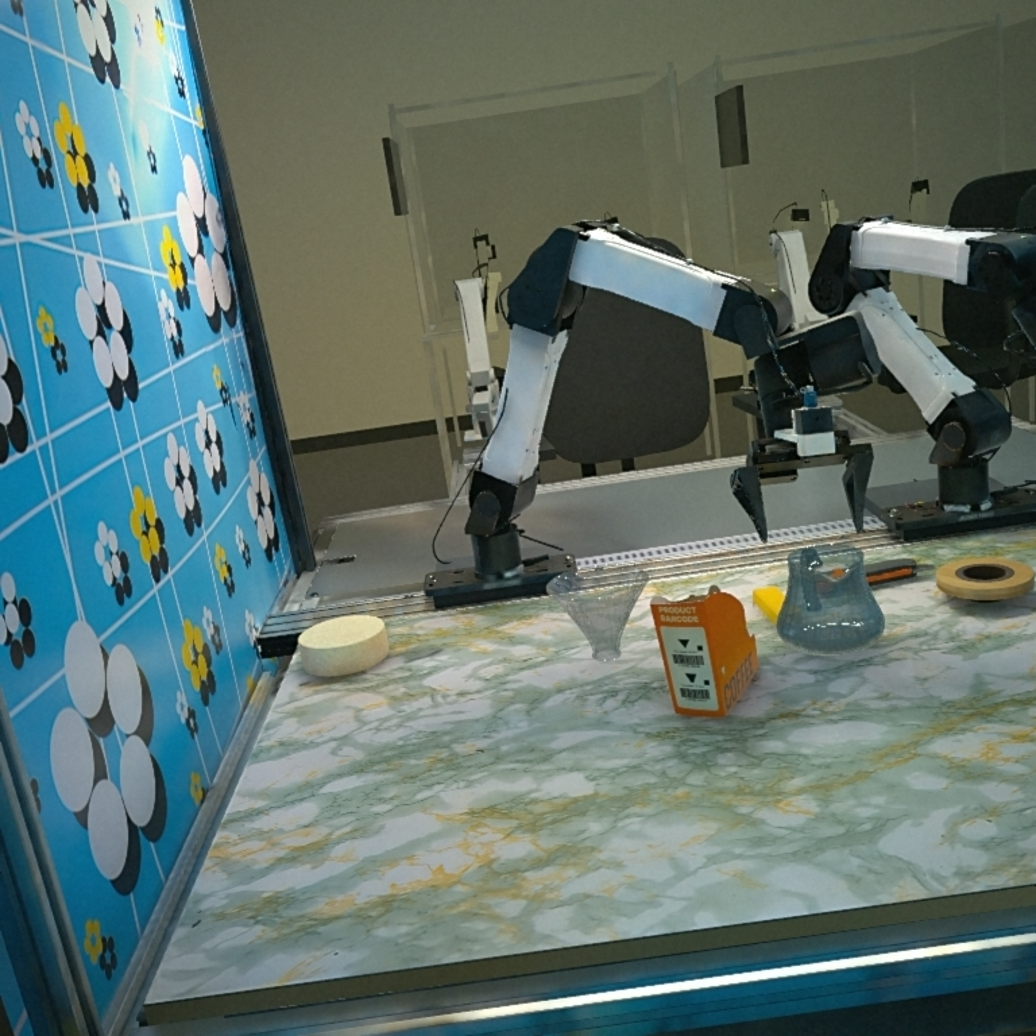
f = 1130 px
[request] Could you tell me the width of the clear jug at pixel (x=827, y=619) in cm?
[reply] 9.1 centimeters.
